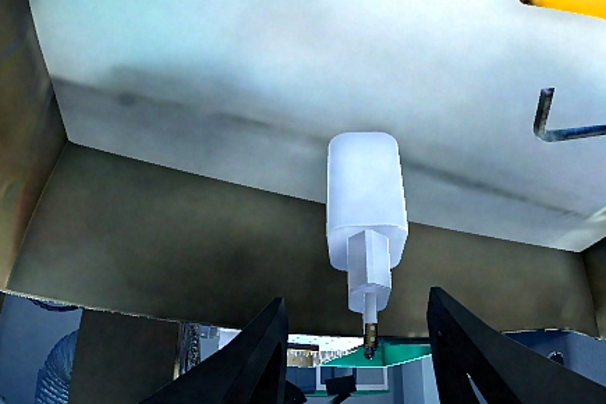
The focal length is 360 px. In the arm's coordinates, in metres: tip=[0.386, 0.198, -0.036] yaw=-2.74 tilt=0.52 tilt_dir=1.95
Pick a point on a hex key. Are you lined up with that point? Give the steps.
Hex key: at (545, 134)
Where the gripper would land: (356, 298)
Error right in the picture ~ 0.080 m
Error up in the picture ~ 0.018 m
Picture right, in the arm's axes = (cos(yaw), sin(yaw)) = (cos(-2.74), sin(-2.74)) = (-0.920, -0.391)
Picture up, in the arm's axes = (-sin(yaw), cos(yaw)) = (0.391, -0.920)
Move = error right * picture right + error up * picture up = 0.080 * (-0.920, -0.391) + 0.018 * (0.391, -0.920) = (-0.067, -0.048) m
New position = tip + move = (0.386, 0.198) + (-0.067, -0.048) = (0.319, 0.150) m
Length of the move = sqrt((-0.067)**2 + (-0.048)**2) = 0.082 m
Lined up (within 0.02 m)? 0.082 >= 0.02, so no
